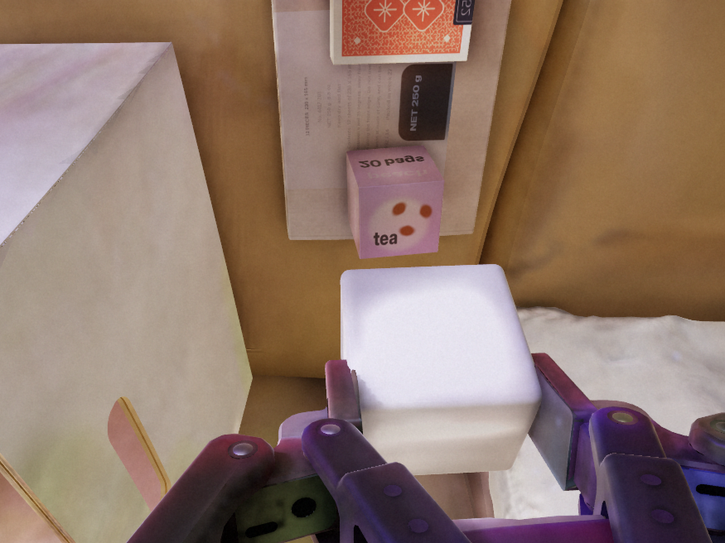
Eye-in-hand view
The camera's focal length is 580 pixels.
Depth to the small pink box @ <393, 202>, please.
41.2 cm

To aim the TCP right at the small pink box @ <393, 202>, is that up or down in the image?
up

